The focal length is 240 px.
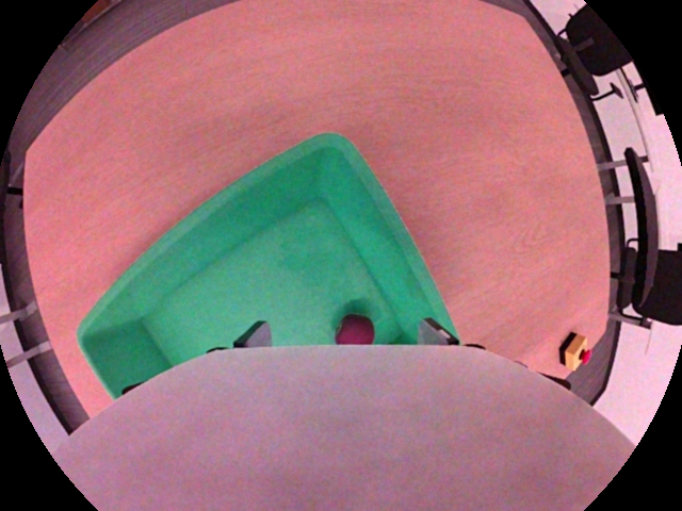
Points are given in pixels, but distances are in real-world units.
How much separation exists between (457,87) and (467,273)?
33.7cm

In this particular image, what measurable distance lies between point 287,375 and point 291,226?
273 millimetres

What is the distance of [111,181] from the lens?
0.27 metres

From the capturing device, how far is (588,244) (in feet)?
1.35

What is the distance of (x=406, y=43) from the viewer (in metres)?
0.32

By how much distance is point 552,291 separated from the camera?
1.292ft

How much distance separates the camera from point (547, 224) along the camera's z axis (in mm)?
379

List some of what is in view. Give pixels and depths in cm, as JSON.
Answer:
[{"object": "stop button", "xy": [568, 350], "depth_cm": 38.3}]

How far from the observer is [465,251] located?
0.35 m

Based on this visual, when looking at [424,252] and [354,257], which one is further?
[424,252]

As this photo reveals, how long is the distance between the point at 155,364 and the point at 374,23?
70.0cm

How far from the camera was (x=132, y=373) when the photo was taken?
221mm

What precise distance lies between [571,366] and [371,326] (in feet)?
1.96

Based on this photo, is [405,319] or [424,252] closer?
[405,319]

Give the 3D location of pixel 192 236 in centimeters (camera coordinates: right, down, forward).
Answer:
(-13.5, -1.7, 19.2)

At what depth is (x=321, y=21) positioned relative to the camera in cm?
29.5

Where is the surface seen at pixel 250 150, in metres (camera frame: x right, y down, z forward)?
(-0.127, -0.148, 0.304)
